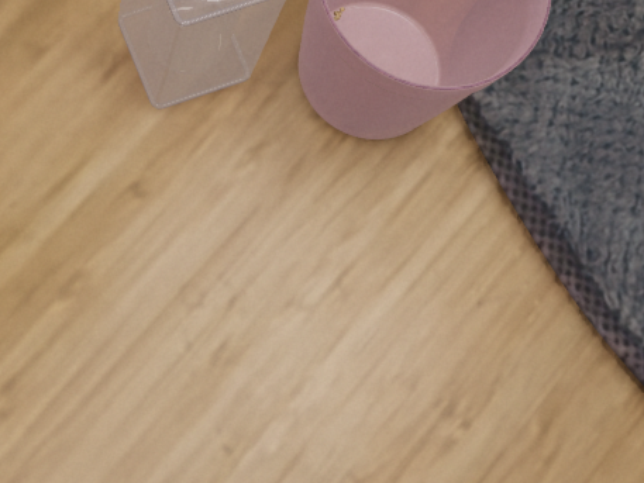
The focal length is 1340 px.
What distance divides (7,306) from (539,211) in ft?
0.64

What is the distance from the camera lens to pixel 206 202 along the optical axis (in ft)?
1.55

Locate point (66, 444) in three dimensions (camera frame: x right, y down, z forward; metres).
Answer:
(-0.085, 0.068, 0.441)

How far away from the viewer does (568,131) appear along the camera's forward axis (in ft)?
1.65

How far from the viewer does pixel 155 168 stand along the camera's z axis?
1.548 feet

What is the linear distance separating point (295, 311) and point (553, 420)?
0.325ft

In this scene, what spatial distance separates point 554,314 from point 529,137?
0.216 feet

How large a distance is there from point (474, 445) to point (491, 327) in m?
0.04

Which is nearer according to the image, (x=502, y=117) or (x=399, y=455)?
(x=399, y=455)

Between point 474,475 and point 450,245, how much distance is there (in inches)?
3.23

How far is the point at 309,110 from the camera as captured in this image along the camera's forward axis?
490 mm

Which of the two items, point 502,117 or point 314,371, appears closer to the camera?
point 314,371

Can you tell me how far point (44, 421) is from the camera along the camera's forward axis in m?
0.44

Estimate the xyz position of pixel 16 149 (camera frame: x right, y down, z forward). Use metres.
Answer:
(-0.107, -0.032, 0.462)

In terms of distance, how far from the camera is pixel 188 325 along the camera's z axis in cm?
46.0

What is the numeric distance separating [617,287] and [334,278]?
4.06 inches

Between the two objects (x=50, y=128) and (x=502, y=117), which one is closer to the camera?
(x=50, y=128)

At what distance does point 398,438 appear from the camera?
18.39 inches

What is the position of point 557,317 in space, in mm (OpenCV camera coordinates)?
(84, 27, 491)

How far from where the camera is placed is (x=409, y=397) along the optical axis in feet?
1.55

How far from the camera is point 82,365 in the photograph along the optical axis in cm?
44.9
